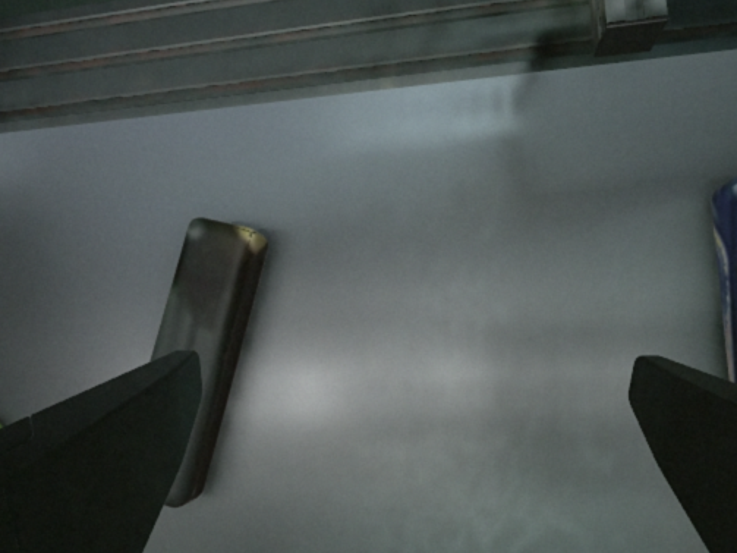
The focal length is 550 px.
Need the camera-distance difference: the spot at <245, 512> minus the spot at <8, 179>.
Just about -5.9cm.
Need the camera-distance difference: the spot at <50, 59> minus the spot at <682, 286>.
Just about 9.7cm.
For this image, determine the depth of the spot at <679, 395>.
The spot at <679, 395> sits about 9.3cm away.
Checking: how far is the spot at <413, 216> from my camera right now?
It's about 31.0cm away.
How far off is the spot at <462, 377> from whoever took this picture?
I'd estimate 29.3cm.
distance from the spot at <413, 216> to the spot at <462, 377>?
The distance is about 9.3cm.
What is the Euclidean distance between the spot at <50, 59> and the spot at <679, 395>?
Close to 42.8cm.
